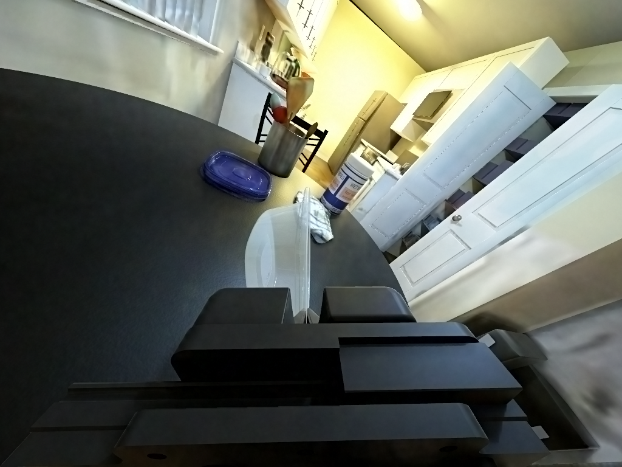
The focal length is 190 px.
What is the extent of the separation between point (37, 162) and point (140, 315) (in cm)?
29.4

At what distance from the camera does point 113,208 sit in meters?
0.290

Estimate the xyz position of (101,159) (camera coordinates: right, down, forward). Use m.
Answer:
(-0.383, -0.135, 0.340)

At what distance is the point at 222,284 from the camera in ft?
0.976

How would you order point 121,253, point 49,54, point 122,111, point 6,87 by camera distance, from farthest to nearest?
point 49,54, point 122,111, point 6,87, point 121,253

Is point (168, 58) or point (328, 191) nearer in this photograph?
point (328, 191)

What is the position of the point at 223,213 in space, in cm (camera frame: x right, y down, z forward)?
(-19.1, -4.3, 41.0)

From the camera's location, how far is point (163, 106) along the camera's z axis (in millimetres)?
609

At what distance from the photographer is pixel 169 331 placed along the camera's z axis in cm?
22.3

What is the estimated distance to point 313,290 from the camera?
39.1cm

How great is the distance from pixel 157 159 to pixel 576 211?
6.625ft

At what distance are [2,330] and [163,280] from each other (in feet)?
0.383

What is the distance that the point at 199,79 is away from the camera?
4.453 ft

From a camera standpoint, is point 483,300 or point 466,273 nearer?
point 483,300

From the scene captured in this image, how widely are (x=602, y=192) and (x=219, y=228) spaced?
6.354 feet

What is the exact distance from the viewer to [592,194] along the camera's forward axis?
42.12 inches

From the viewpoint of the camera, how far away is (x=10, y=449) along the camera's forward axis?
132mm

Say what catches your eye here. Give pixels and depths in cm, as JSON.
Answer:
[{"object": "metal utensil holder", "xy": [290, 140], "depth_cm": 61.4}, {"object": "blue lid", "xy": [249, 178], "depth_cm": 54.6}, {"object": "black chair", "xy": [322, 134], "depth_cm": 135.5}, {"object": "brown wooden spatula", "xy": [294, 89], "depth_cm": 51.7}]
